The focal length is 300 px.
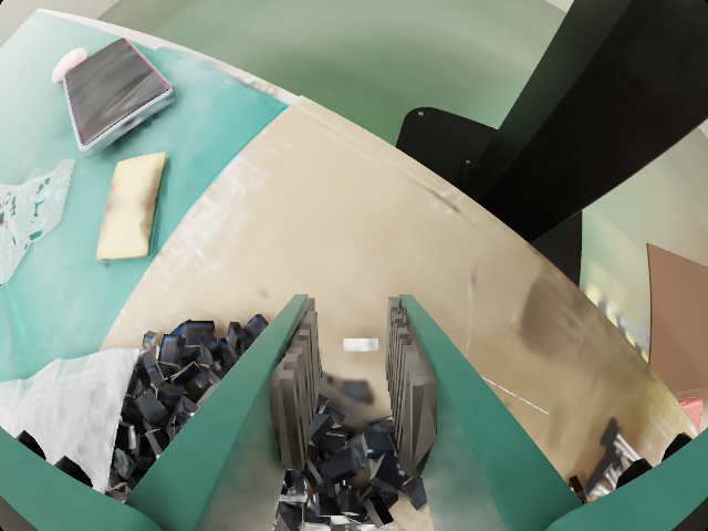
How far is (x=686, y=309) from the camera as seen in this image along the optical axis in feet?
2.824

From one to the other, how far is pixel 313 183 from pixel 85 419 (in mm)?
144

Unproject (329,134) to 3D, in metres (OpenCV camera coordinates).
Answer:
(-0.013, -0.066, 0.143)

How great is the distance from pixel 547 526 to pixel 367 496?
11.0 cm

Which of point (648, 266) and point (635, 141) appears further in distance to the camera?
point (648, 266)

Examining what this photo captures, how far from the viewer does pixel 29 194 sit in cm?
13.9

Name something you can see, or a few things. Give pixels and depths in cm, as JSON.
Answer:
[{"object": "small rectangular component", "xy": [347, 343], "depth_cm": 11.1}, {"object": "dark rectangular slab", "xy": [136, 91], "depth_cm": 14.5}, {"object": "yellow sponge", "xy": [121, 238], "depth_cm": 13.1}, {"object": "black component", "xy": [147, 406], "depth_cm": 8.9}]

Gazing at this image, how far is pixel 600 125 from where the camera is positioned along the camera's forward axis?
20.5 cm

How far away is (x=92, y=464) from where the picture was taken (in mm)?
61

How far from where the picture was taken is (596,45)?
0.147m

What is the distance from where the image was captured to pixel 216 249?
5.07 inches

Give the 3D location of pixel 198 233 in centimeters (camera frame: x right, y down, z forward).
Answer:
(-7.4, -1.5, 13.1)

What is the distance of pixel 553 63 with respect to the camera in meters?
0.232

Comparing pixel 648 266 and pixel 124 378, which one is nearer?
pixel 124 378

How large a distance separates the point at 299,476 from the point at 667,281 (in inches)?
68.02

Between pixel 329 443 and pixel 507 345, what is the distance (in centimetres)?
8.5

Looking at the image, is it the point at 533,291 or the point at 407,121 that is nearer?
the point at 533,291

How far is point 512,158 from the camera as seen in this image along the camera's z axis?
1.102 feet
